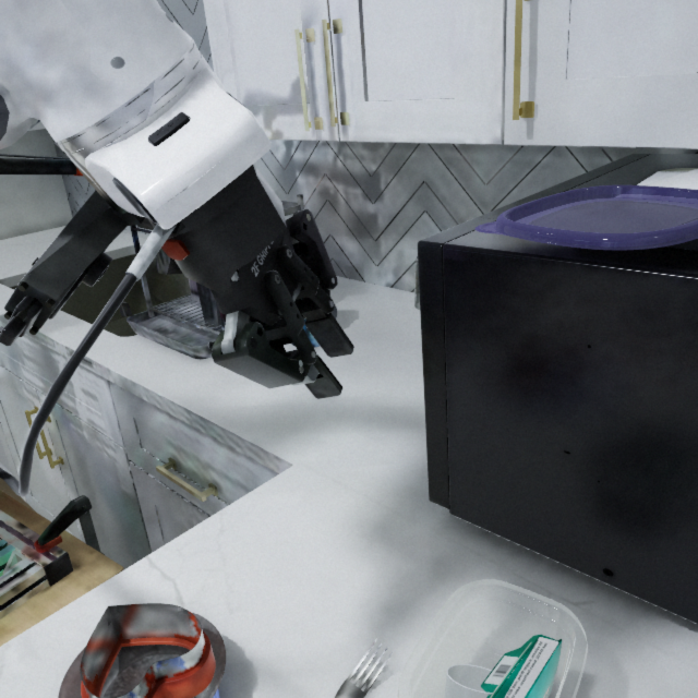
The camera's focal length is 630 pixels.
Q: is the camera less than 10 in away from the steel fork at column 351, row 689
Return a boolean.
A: False
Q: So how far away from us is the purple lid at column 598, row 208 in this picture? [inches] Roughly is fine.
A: 22
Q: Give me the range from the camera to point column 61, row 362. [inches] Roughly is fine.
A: 55
